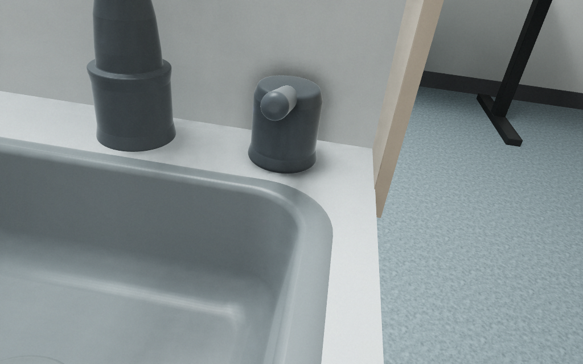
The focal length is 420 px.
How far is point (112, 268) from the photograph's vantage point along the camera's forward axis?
0.752 feet

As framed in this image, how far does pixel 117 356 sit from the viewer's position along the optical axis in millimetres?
193

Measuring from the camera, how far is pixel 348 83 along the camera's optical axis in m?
0.240

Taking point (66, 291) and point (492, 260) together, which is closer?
point (66, 291)

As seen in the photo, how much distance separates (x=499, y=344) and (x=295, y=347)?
1125mm

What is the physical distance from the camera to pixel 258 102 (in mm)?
211

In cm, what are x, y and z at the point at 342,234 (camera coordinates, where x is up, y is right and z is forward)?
(-2.3, 2.2, 18.5)

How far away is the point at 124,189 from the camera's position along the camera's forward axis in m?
0.212

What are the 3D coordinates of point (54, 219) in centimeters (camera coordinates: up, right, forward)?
(-2.0, -12.6, 22.5)

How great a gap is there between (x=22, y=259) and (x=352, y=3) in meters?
0.224

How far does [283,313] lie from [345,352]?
0.024 m

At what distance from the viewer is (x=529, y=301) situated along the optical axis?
1199 millimetres

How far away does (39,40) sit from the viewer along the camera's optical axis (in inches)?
9.95

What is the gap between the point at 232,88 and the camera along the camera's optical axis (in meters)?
0.251

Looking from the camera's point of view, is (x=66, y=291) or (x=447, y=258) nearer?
(x=66, y=291)

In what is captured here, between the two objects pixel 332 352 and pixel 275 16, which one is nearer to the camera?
pixel 332 352

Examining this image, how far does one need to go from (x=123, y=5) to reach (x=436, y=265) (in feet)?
4.123

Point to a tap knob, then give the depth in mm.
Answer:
(287,111), 172 mm
